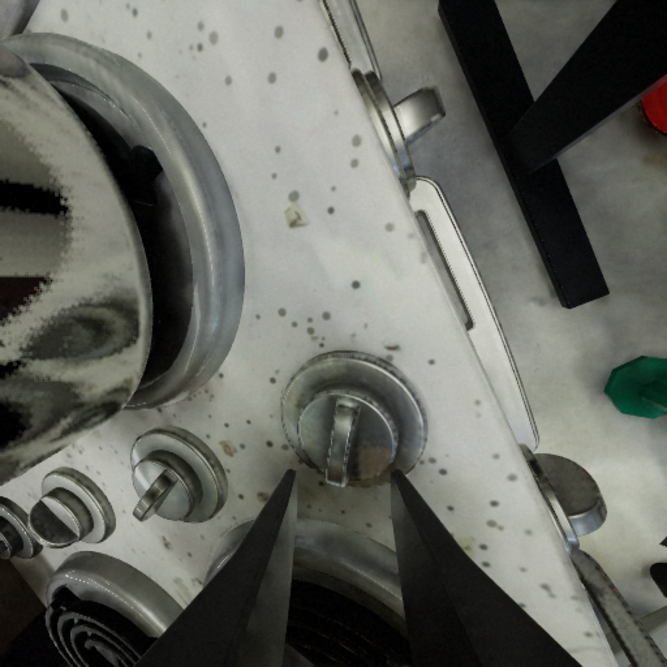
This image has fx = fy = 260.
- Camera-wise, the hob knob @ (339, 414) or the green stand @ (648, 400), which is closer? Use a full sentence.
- In the depth comparison of the hob knob @ (339, 414) and the green stand @ (648, 400), the closer one is the hob knob.
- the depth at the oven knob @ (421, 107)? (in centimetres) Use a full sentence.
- Along the camera's viewing axis, the oven knob @ (421, 107) is 9.4 centimetres out.
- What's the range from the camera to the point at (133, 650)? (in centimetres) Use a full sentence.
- The z-distance from the camera to the point at (133, 650) is 15.1 centimetres.
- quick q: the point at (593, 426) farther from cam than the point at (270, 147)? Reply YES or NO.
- YES.
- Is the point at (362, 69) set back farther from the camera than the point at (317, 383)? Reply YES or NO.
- YES.
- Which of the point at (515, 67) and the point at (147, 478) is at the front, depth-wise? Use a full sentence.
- Looking at the point at (515, 67) and the point at (147, 478), the camera sits closer to the point at (147, 478).
